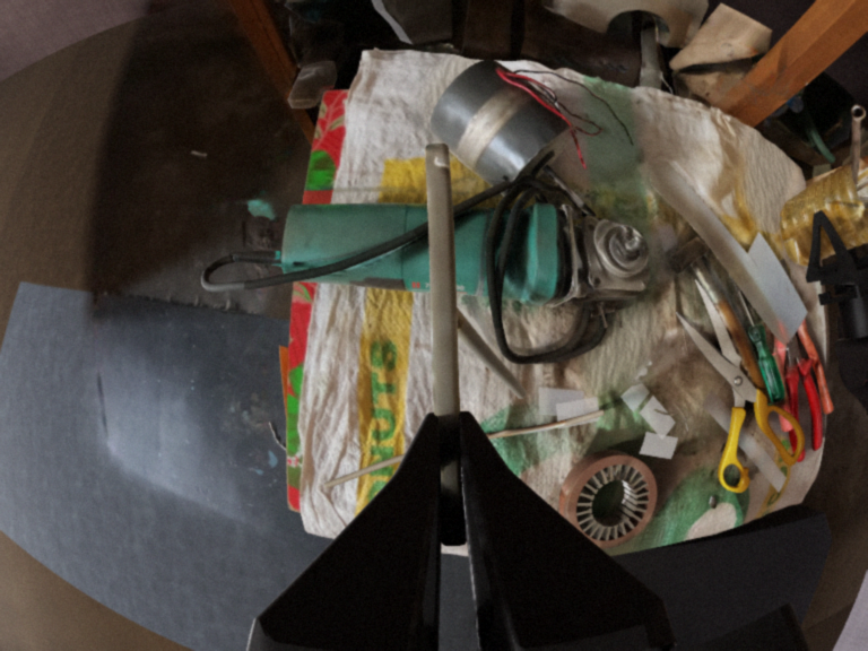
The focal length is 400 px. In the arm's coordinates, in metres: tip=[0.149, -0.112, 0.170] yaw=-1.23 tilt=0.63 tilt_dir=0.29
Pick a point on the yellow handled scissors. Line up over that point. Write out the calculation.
Yellow handled scissors: pixel (732, 369)
Where the gripper would land: (436, 387)
Gap right in the picture ≈ 0.300 m
Gap up in the picture ≈ -0.008 m, ignoring height (the point only appears above the landing spot because of the viewpoint)
Picture right, in the arm's axes = (cos(yaw), sin(yaw)) = (cos(-1.23), sin(-1.23)) = (0.334, -0.942)
Picture up, in the arm's axes = (-sin(yaw), cos(yaw)) = (0.942, 0.334)
Move = gap right × picture right + gap up × picture up = 0.300 × (0.334, -0.942) + (-0.008) × (0.942, 0.334) = (0.093, -0.285) m
Goal = tip + move = (0.149, -0.112) + (0.093, -0.285) = (0.242, -0.397) m
Length of the move = √(0.093² + (-0.285)²) = 0.300 m
Already lined up (within 0.02 m)? 0.300 ≥ 0.02, so no
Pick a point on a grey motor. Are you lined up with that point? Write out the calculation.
Grey motor: pixel (489, 148)
Where the gripper would land: (436, 387)
Gap right in the picture ≈ 0.048 m
Gap up in the picture ≈ 0.178 m
Picture right, in the arm's axes = (cos(yaw), sin(yaw)) = (cos(-1.23), sin(-1.23)) = (0.334, -0.942)
Picture up, in the arm's axes = (-sin(yaw), cos(yaw)) = (0.942, 0.334)
Move = gap right × picture right + gap up × picture up = 0.048 × (0.334, -0.942) + 0.178 × (0.942, 0.334) = (0.184, 0.014) m
Goal = tip + move = (0.149, -0.112) + (0.184, 0.014) = (0.333, -0.098) m
Length of the move = √(0.184² + 0.014²) = 0.185 m
Lined up (within 0.02 m)? 0.185 ≥ 0.02, so no
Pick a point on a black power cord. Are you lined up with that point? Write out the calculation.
Black power cord: pixel (596, 305)
Where the gripper would land: (436, 387)
Gap right in the picture ≈ 0.140 m
Gap up in the picture ≈ 0.061 m
Picture right, in the arm's axes = (cos(yaw), sin(yaw)) = (cos(-1.23), sin(-1.23)) = (0.334, -0.942)
Picture up, in the arm's axes = (-sin(yaw), cos(yaw)) = (0.942, 0.334)
Move = gap right × picture right + gap up × picture up = 0.140 × (0.334, -0.942) + 0.061 × (0.942, 0.334) = (0.104, -0.112) m
Goal = tip + move = (0.149, -0.112) + (0.104, -0.112) = (0.253, -0.224) m
Length of the move = √(0.104² + (-0.112)²) = 0.153 m
Lined up (within 0.02 m)? 0.153 ≥ 0.02, so no
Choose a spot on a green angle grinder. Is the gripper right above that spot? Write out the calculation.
Green angle grinder: pixel (552, 250)
Where the gripper would land: (436, 387)
Gap right in the picture ≈ 0.088 m
Gap up in the picture ≈ 0.096 m
Picture right, in the arm's axes = (cos(yaw), sin(yaw)) = (cos(-1.23), sin(-1.23)) = (0.334, -0.942)
Picture up, in the arm's axes = (-sin(yaw), cos(yaw)) = (0.942, 0.334)
Move = gap right × picture right + gap up × picture up = 0.088 × (0.334, -0.942) + 0.096 × (0.942, 0.334) = (0.120, -0.051) m
Goal = tip + move = (0.149, -0.112) + (0.120, -0.051) = (0.269, -0.163) m
Length of the move = √(0.120² + (-0.051)²) = 0.130 m
Lined up (within 0.02 m)? 0.130 ≥ 0.02, so no
